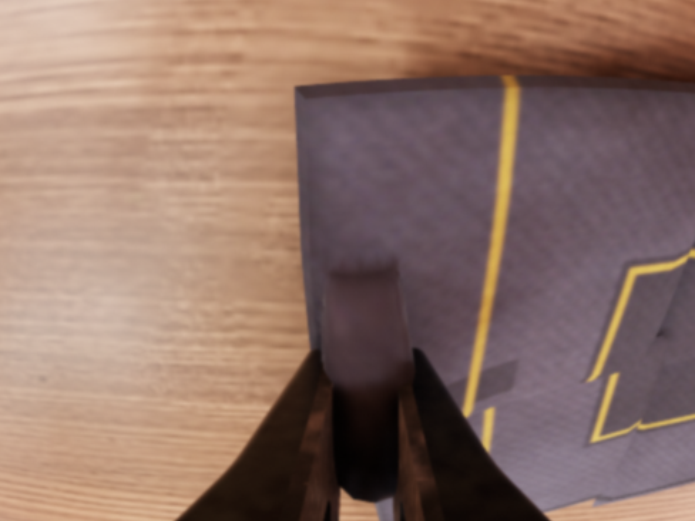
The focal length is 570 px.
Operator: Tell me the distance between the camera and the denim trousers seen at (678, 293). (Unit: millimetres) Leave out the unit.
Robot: 116
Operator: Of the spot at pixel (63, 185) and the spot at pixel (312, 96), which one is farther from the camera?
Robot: spot at pixel (63, 185)
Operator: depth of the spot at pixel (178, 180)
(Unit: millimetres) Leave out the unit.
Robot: 113
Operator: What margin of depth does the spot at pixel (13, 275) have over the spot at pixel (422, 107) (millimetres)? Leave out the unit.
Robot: 47
